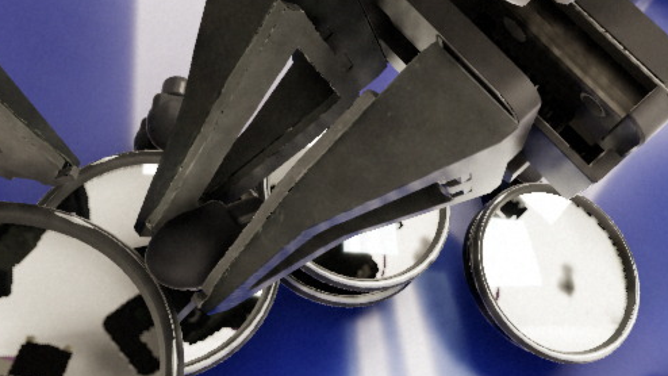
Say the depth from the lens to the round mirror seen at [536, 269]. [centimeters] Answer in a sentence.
I'd say 21.1 cm.
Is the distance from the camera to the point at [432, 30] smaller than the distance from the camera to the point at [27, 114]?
yes
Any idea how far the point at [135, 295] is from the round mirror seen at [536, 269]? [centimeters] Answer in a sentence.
That's roughly 15.6 cm.
